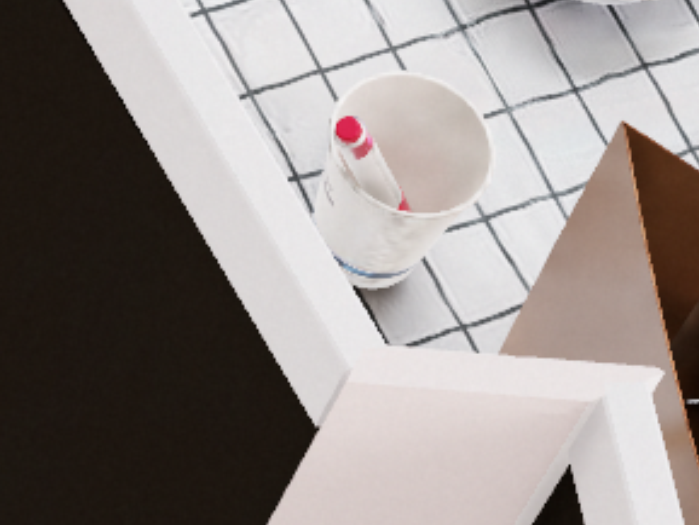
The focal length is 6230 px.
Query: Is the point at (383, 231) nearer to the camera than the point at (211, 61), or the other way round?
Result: point at (211, 61)
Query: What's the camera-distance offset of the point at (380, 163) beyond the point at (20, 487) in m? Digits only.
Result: 1.02
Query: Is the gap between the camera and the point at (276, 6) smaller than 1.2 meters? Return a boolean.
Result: false
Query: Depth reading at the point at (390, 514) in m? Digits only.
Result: 1.59
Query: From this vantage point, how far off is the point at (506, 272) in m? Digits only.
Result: 2.84
